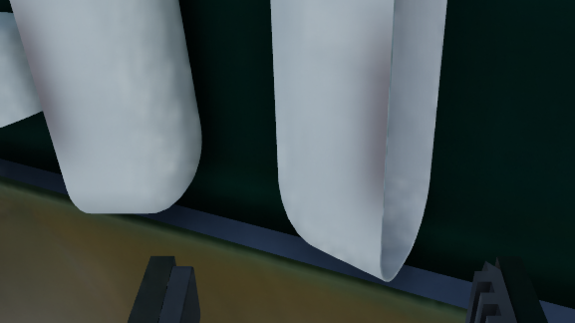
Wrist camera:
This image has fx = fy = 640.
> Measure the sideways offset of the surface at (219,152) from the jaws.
Left by 0.036 m.
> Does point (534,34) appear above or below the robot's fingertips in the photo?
Above.
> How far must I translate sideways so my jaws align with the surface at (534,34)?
Right by 0.050 m.
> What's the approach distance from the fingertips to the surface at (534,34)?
0.074 m.
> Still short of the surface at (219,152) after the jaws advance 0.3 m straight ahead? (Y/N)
N.
